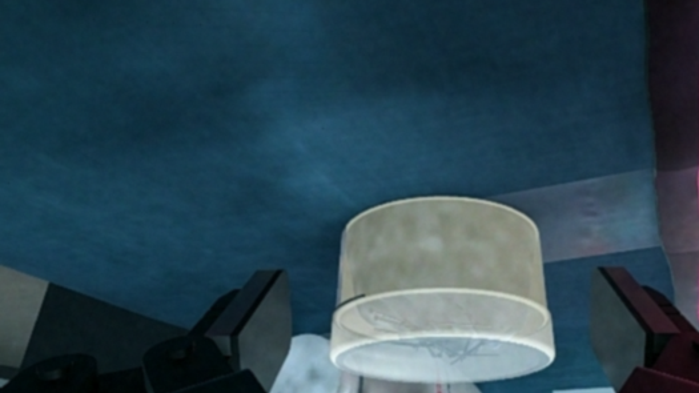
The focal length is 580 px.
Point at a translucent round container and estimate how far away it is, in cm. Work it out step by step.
Position in the image: (499, 257)
Edge pixels: (339, 259), (540, 250)
Size in pixels = sqrt((540 - 339)^2 + (259 - 250)^2) = 201 px
Physical size ≈ 5.4 cm
Distance from the camera = focal length * physical size / size in pixels = 580 * 5.4 / 201 = 15.6 cm
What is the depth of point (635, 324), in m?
0.114
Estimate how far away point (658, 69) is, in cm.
10.3
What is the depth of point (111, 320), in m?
0.440
